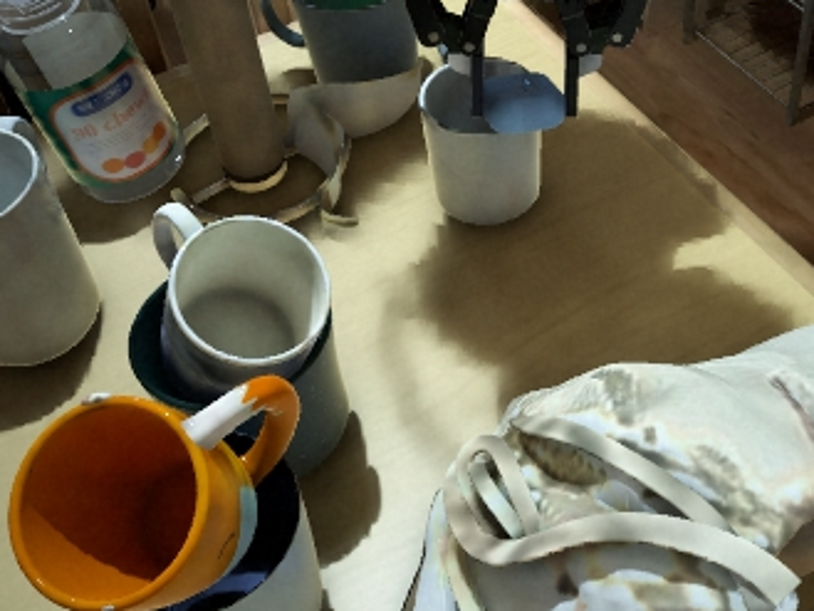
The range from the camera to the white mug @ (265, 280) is 60.9cm.
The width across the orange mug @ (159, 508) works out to 9.8cm.
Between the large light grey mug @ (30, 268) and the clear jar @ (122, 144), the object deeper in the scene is the clear jar.
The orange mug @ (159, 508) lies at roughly 52.7cm from the camera.
